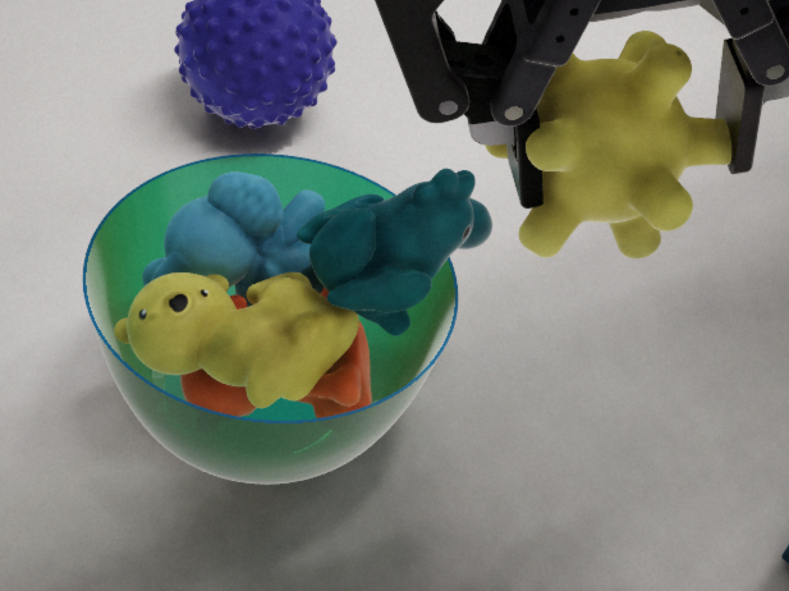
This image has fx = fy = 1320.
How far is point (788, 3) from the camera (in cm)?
36.4
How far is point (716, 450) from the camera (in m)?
0.62
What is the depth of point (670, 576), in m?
0.57
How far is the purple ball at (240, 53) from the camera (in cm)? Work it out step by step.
True span ≈ 8.3 cm
Endpoints: (175, 53), (332, 53)
Span in the image = 332 − 175 = 157 px
Depth = focal length × true span ÷ span in the image = 1320 × 8.3 ÷ 157 = 69.8 cm
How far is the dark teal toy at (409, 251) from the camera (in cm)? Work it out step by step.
True span ≈ 7.6 cm
Endpoints: (327, 289), (489, 215)
Span in the image = √((489 − 327)² + (289 − 215)²) = 178 px
Depth = focal length × true span ÷ span in the image = 1320 × 7.6 ÷ 178 = 56.4 cm
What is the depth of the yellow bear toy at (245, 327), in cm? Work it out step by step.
True span ≈ 8.5 cm
Endpoints: (140, 290), (336, 360)
Span in the image = √((336 − 140)² + (360 − 290)²) = 208 px
Depth = focal length × true span ÷ span in the image = 1320 × 8.5 ÷ 208 = 53.9 cm
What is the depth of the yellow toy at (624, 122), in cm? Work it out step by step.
True span ≈ 6.5 cm
Endpoints: (624, 45), (624, 255)
Span in the image = 255 − 45 = 210 px
Depth = focal length × true span ÷ span in the image = 1320 × 6.5 ÷ 210 = 40.9 cm
